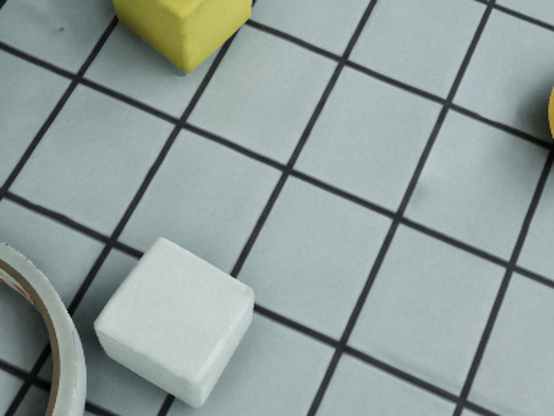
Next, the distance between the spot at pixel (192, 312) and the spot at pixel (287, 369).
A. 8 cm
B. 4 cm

B

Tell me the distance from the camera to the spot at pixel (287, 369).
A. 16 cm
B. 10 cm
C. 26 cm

C

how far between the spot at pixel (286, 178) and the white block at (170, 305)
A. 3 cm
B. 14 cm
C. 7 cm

C

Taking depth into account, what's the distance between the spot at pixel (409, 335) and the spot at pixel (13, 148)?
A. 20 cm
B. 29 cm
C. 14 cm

C

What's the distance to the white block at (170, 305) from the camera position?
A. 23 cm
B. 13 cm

A

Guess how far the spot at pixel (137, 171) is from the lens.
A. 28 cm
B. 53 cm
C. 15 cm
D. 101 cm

A

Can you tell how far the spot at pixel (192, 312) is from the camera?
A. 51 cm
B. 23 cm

B

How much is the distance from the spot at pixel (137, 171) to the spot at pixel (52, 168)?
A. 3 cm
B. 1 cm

A

